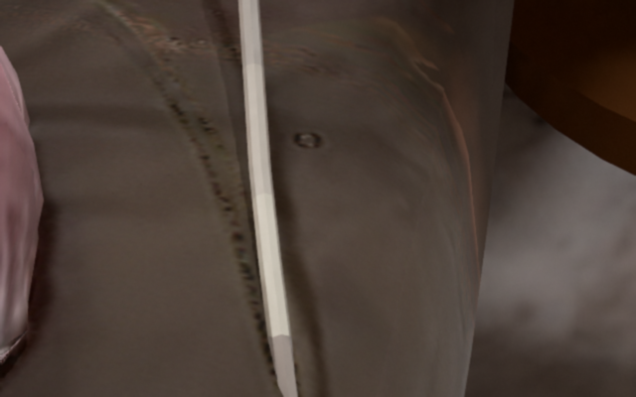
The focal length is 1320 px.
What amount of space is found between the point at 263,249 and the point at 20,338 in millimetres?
69

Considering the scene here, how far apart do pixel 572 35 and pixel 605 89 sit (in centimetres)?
6.9

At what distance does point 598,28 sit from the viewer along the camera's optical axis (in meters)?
0.93

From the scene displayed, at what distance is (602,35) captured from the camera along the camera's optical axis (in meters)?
0.92

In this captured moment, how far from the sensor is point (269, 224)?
0.36 meters

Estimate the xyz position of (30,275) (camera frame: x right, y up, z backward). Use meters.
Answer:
(-0.075, -0.020, -0.344)

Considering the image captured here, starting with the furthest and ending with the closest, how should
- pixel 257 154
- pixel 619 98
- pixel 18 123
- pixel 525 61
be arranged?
pixel 525 61 > pixel 619 98 > pixel 257 154 > pixel 18 123

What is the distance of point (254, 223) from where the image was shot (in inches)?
14.50

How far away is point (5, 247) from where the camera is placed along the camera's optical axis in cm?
32.6

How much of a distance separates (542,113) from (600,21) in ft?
0.26

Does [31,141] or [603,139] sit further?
[603,139]

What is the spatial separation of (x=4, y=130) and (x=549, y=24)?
675mm

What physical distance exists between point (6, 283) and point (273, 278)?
71 millimetres

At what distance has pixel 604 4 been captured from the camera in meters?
0.95

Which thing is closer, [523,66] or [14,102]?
[14,102]

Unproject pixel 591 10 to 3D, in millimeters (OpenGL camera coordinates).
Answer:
(197, 135, -947)

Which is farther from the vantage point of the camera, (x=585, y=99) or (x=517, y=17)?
(x=517, y=17)

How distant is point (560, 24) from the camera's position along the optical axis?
3.080 ft

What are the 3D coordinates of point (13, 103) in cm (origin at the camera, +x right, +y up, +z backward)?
(-7.6, 2.4, -32.9)

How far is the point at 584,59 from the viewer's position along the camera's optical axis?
90.3 cm

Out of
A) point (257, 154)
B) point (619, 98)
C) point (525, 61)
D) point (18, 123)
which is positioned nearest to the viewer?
point (18, 123)

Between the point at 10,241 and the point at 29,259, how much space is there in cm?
1.4

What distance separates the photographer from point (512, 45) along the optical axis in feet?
3.06
